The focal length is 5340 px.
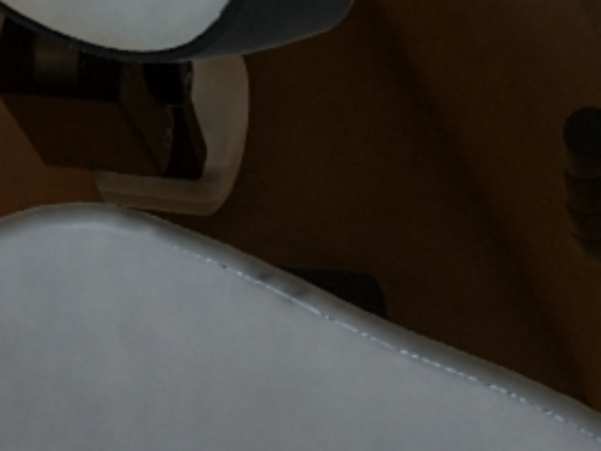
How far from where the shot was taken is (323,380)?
913 millimetres

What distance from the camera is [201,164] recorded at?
1.188m

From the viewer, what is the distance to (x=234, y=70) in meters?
1.459

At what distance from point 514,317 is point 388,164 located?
0.057m

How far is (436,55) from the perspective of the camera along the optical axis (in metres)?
1.458

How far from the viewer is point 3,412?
3.047ft

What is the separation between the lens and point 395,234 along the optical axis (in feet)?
4.826

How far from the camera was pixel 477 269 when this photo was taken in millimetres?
1468

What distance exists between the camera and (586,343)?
4.701 ft

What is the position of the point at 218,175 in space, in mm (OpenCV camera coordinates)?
(-22, -14, 1448)

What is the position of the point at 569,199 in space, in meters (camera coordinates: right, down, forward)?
(0.051, -0.005, 1.013)

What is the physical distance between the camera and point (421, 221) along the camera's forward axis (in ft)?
4.832

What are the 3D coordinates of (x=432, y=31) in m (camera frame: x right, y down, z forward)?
(0.036, -0.053, 1.453)

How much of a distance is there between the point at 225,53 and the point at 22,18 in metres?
0.041
